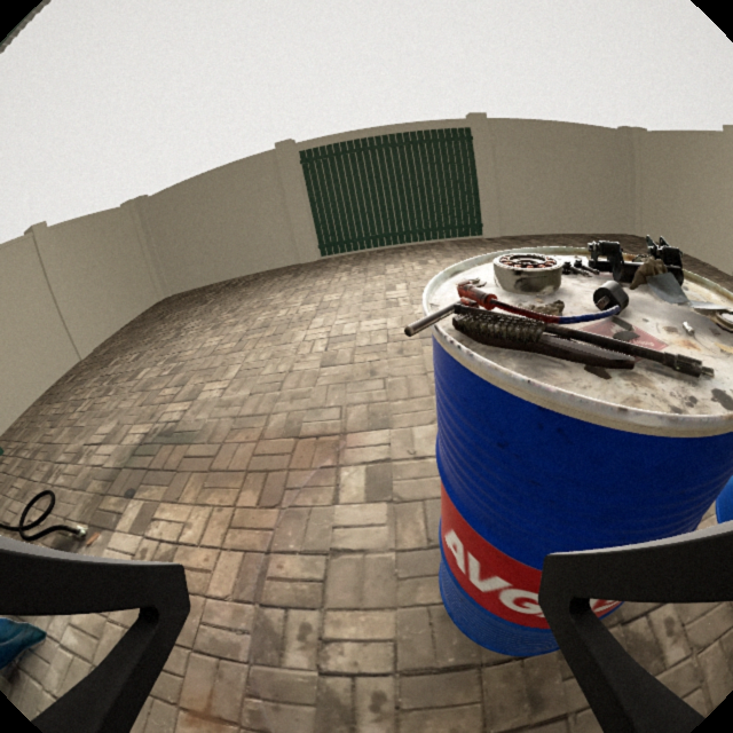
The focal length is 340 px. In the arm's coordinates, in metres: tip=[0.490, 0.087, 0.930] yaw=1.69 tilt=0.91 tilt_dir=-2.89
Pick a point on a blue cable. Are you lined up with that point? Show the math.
Blue cable: pixel (585, 318)
Spot straight below the gripper: (429, 704)
Error right in the image ≈ 0.244 m
Error up in the image ≈ 0.286 m
Image right, in the arm's axes = (cos(yaw), sin(yaw)) = (cos(1.69), sin(1.69)) = (-0.119, 0.993)
Image up, in the arm's axes = (-sin(yaw), cos(yaw)) = (-0.993, -0.119)
Move = error right · image right + error up · image up = 0.244 · (-0.119, 0.993) + 0.286 · (-0.993, -0.119) = (-0.313, 0.208) m
New position = tip + move = (0.490, 0.087) + (-0.313, 0.208) = (0.177, 0.295) m
Length of the move = √((-0.313)² + 0.208²) = 0.376 m
Lined up (within 0.02 m)? 0.376 ≥ 0.02, so no
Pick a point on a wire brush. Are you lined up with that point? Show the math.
Wire brush: pixel (523, 338)
Spot straight below the gripper: (429, 704)
Error right in the image ≈ 0.153 m
Error up in the image ≈ 0.270 m
Image right, in the arm's axes = (cos(yaw), sin(yaw)) = (cos(1.69), sin(1.69)) = (-0.119, 0.993)
Image up, in the arm's axes = (-sin(yaw), cos(yaw)) = (-0.993, -0.119)
Move = error right · image right + error up · image up = 0.153 · (-0.119, 0.993) + 0.270 · (-0.993, -0.119) = (-0.286, 0.120) m
New position = tip + move = (0.490, 0.087) + (-0.286, 0.120) = (0.204, 0.207) m
Length of the move = √((-0.286)² + 0.120²) = 0.310 m
Lined up (within 0.02 m)? 0.310 ≥ 0.02, so no
